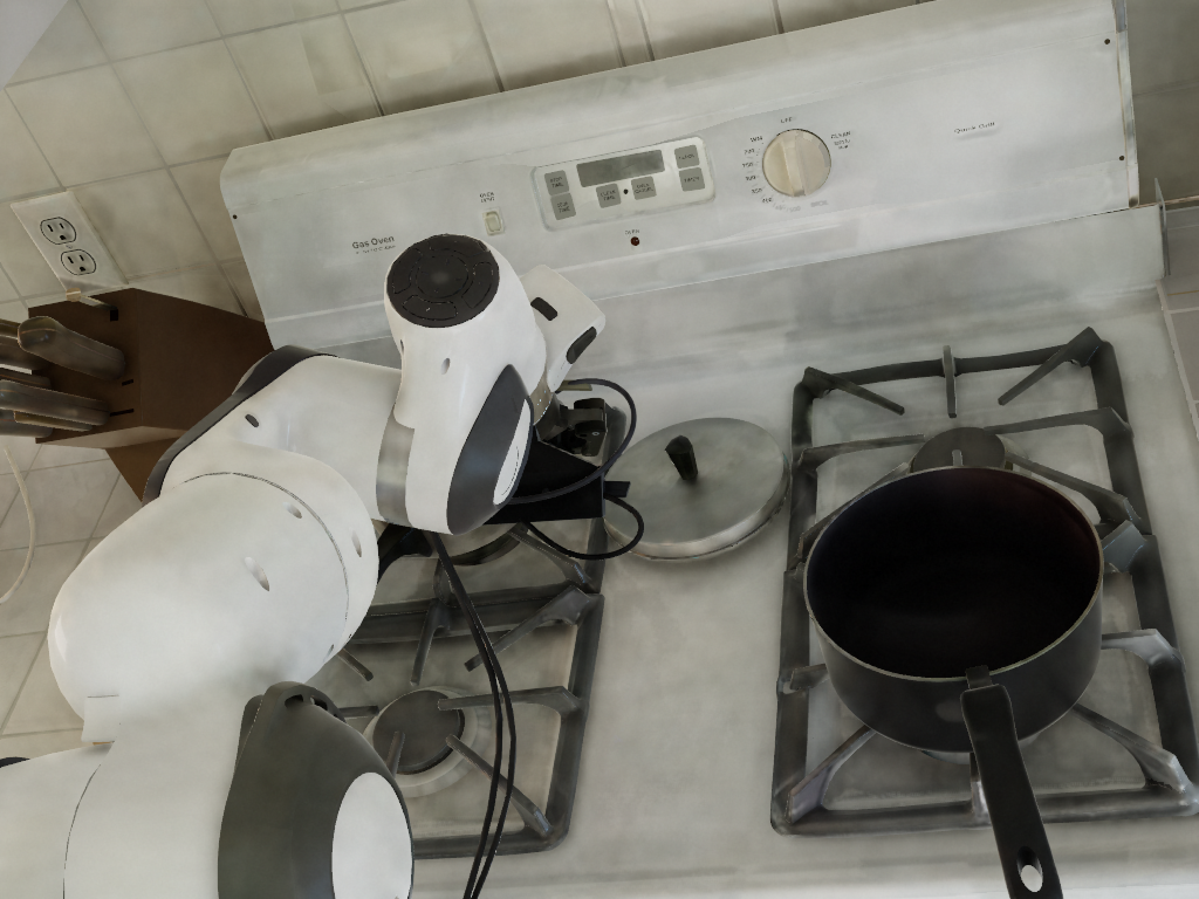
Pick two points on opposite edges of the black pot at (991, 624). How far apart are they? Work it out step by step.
Actual span ≈ 15.8 cm
Opposite edges: (830, 677), (1087, 685)
Span in pixels = √((1087 − 830)² + (685 − 677)²) = 257 px
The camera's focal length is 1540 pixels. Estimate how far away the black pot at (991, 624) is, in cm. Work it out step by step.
Depth = focal length × actual span ÷ span in pixels = 1540 × 15.8 ÷ 257 = 94.7 cm
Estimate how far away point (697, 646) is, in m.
1.136
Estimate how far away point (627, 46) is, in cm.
129.7
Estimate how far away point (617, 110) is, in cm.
123.0
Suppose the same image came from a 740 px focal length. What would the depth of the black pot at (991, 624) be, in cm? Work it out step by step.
Depth = focal length × actual span ÷ span in pixels = 740 × 15.8 ÷ 257 = 45.5 cm
